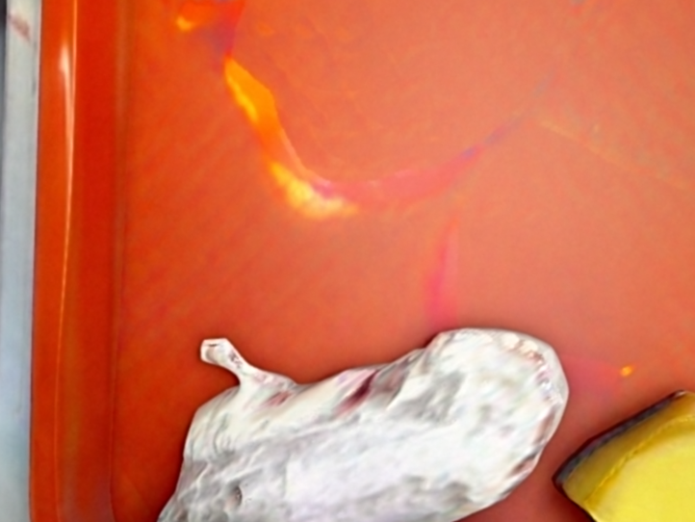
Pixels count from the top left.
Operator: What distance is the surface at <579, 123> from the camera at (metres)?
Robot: 0.209 m.
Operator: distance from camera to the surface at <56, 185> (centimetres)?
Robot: 18.9 cm.
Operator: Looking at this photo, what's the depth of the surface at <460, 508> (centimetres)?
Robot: 19.4 cm.
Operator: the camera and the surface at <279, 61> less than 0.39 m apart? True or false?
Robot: True.
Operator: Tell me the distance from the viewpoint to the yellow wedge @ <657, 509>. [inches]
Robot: 7.3 in.
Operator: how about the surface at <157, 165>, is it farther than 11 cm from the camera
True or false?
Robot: True.
